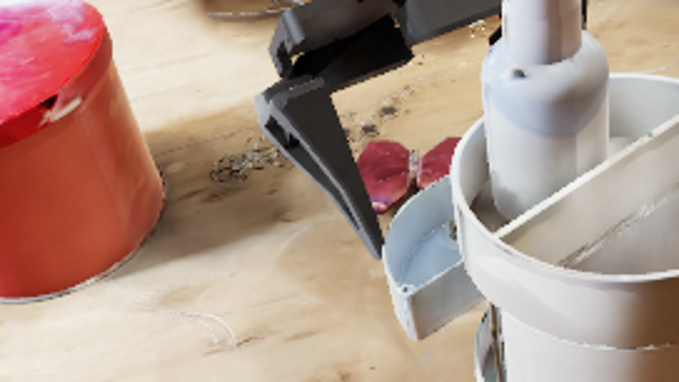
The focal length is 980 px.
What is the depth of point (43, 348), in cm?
51.3
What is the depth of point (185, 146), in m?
0.62
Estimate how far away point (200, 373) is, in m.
0.48
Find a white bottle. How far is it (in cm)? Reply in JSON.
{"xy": [545, 36], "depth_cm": 29.1}
